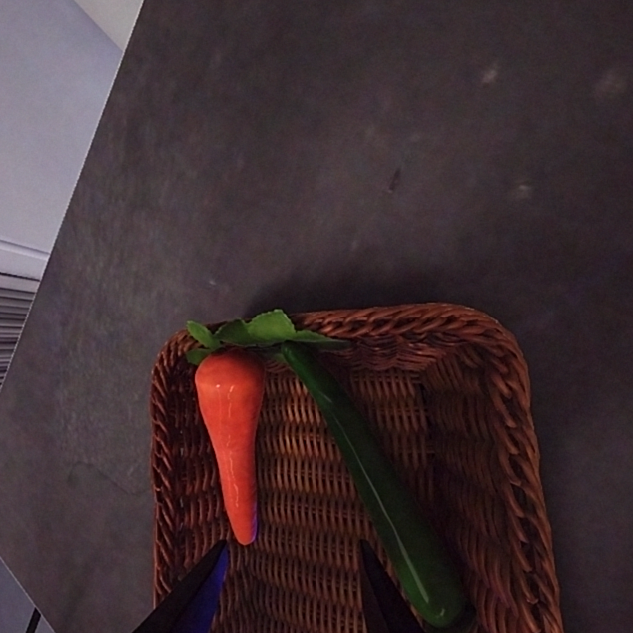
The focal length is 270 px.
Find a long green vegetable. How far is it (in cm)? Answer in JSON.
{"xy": [425, 579], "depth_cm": 12.6}
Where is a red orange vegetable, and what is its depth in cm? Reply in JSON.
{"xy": [217, 385], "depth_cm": 14.1}
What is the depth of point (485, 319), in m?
0.111
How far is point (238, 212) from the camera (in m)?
0.231
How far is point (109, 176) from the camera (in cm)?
28.8
